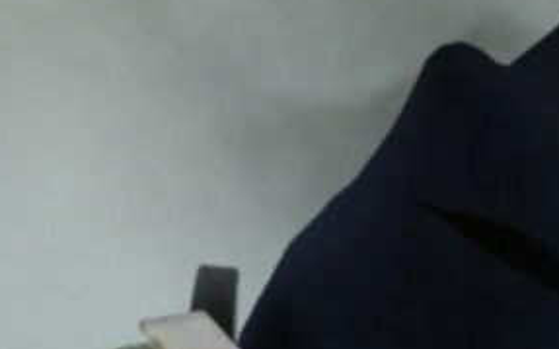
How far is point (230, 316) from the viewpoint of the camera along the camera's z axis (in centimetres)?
14.0

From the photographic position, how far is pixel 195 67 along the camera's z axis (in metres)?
0.208

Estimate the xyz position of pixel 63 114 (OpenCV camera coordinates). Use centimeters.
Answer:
(-4.8, -1.3, 19.9)

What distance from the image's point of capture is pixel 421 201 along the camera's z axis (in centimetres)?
12.7

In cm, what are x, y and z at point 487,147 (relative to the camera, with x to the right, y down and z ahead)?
(2.9, -0.4, 12.5)

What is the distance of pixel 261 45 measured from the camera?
213 mm

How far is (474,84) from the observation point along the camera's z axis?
0.132m

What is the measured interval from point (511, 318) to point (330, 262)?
3.4cm

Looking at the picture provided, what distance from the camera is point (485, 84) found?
13.2cm

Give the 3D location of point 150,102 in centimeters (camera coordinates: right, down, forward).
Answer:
(-2.9, -1.7, 20.7)

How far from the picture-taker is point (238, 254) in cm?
22.7

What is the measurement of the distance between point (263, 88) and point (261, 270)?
0.047 meters

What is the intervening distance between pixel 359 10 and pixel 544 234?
0.113 metres

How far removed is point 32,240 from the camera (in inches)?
8.07

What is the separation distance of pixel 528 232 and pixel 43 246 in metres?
0.124

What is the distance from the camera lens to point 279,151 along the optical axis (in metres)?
0.223
